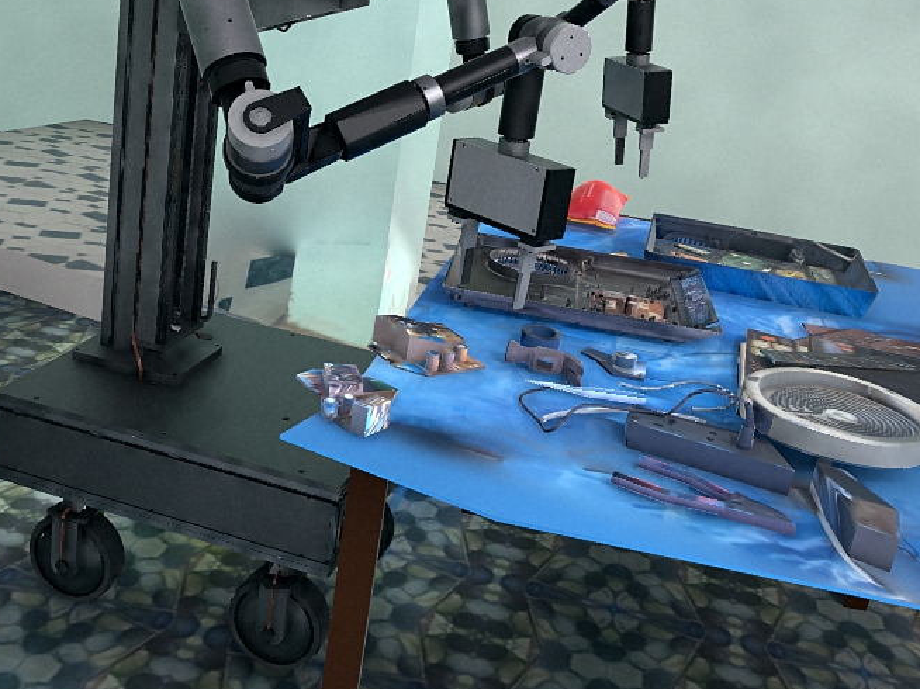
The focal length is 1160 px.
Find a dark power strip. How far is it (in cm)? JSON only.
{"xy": [667, 433], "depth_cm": 116.3}
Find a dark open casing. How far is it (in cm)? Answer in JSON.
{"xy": [854, 267], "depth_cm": 191.4}
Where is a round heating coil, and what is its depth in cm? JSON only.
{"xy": [778, 398], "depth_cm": 124.3}
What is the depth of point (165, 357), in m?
1.84
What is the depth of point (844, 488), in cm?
107.6
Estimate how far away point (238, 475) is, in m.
1.59
